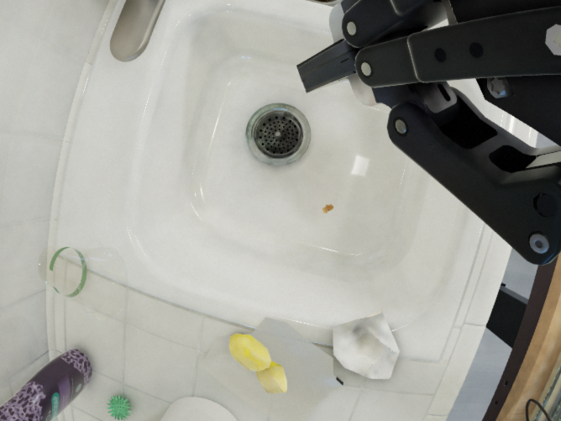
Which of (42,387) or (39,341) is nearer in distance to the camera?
(42,387)

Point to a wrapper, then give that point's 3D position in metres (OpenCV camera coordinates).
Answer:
(317, 371), at (0.040, 0.208, 0.408)

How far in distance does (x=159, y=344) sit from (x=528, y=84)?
1.602 ft

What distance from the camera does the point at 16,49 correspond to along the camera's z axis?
0.267 metres

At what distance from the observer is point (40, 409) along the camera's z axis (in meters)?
0.317

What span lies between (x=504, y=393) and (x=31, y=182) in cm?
81.1

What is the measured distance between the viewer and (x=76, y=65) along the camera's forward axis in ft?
1.236

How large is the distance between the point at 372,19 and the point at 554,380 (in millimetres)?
627

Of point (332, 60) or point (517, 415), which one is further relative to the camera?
point (517, 415)

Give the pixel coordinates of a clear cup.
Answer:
(89, 271)

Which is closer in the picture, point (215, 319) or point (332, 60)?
point (332, 60)

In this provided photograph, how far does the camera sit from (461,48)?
5.5 centimetres

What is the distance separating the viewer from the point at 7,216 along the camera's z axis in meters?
0.330

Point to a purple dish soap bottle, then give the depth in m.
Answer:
(78, 372), 0.410 m

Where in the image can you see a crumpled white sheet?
(352, 349)

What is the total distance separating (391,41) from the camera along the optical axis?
0.248ft

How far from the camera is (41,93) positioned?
33.4 cm

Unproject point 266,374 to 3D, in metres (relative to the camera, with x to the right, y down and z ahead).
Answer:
(-0.023, 0.202, 0.392)

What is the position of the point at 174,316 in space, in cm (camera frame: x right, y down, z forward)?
(-14.3, 13.9, 42.6)

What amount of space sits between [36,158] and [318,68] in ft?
1.358

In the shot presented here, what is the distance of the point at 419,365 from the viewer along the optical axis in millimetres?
404
